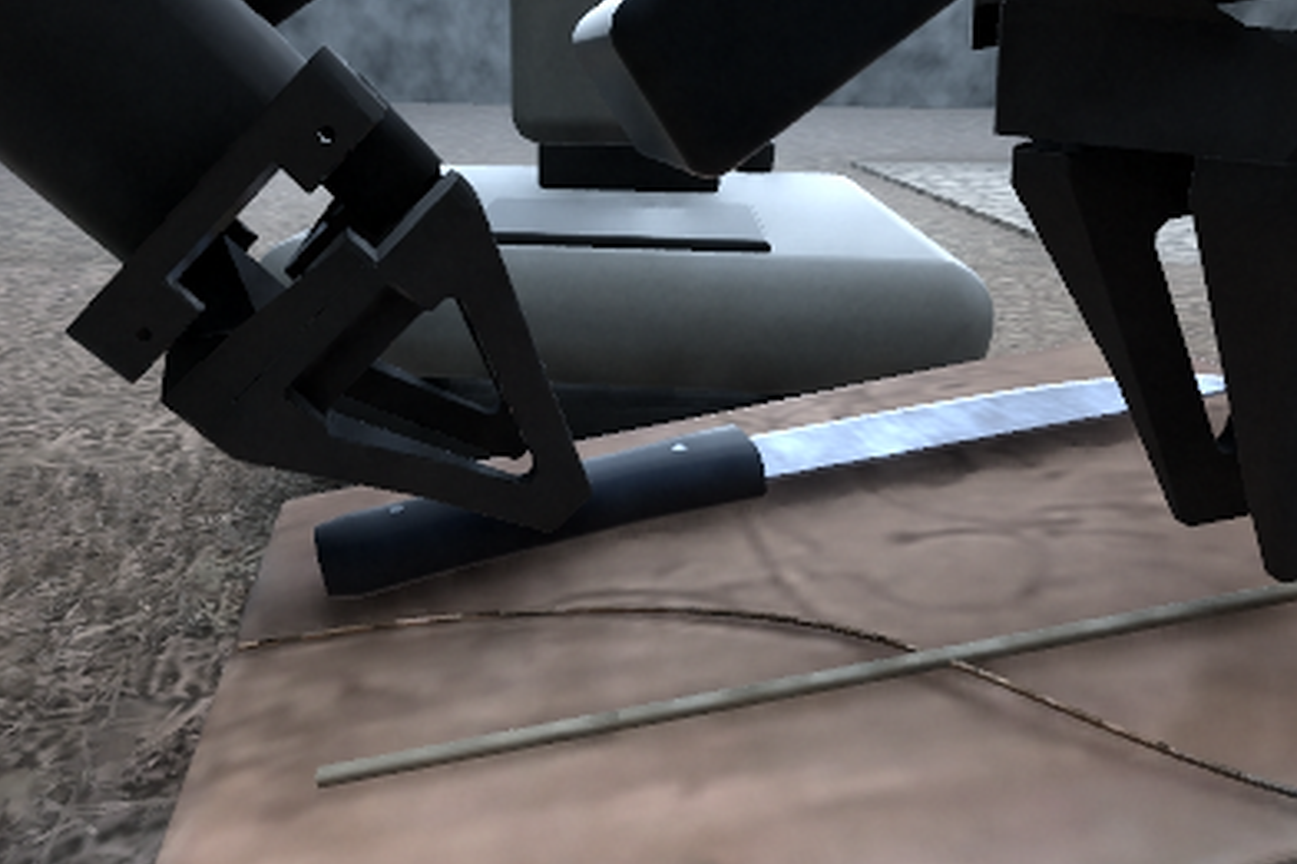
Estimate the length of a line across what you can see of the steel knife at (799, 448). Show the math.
Physical span ≈ 21.8 cm
Endpoints: (318, 563), (1103, 377)
Span in pixels = sqrt((1103 - 318)^2 + (563 - 377)^2) = 807 px
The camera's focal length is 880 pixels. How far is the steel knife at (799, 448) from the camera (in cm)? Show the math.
Depth = focal length * physical span / span in pixels = 880 * 21.8 / 807 = 23.8 cm
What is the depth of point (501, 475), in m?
0.195
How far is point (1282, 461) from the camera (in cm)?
13.1
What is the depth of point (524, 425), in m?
0.187
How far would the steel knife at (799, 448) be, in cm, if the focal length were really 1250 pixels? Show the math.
Depth = focal length * physical span / span in pixels = 1250 * 21.8 / 807 = 33.8 cm
